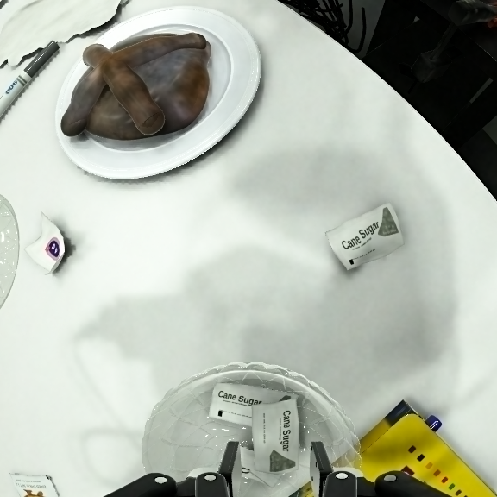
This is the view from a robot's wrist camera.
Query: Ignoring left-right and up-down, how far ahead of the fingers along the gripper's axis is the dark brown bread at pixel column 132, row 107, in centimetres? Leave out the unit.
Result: 2.2
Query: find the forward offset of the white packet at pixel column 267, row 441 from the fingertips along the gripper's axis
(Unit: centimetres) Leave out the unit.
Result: 3.5
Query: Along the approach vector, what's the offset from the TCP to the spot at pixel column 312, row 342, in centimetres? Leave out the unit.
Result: 6.2
